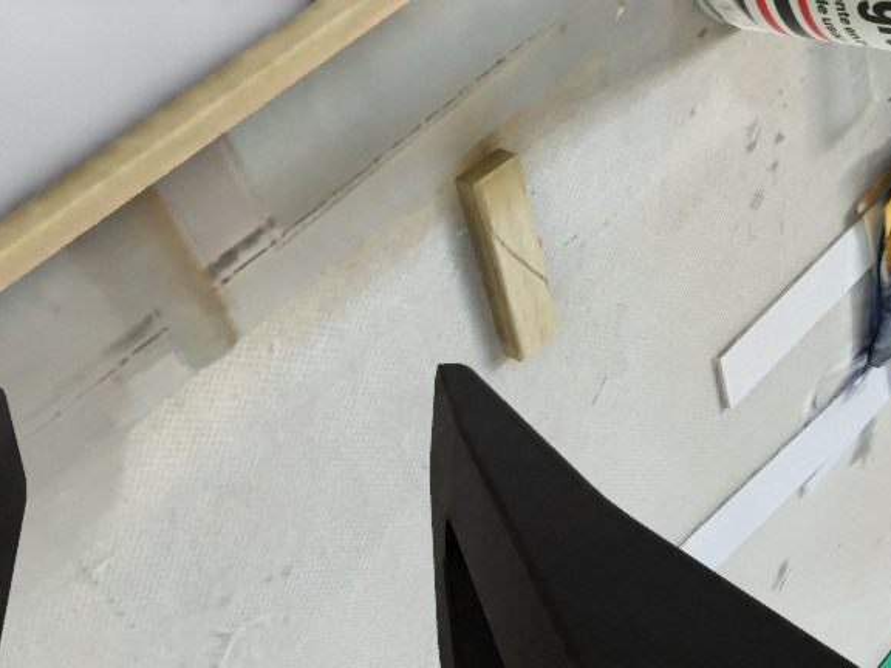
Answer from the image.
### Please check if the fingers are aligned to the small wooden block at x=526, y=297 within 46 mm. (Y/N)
N

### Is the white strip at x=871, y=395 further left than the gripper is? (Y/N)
N

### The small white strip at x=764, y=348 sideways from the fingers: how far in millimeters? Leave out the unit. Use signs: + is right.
+155

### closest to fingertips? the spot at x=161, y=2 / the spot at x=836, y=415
spot at x=161, y=2

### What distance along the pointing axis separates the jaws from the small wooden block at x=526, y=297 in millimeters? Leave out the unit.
143

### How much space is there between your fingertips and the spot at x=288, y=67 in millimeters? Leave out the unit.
102

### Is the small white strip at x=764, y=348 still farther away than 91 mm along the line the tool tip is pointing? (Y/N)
Y

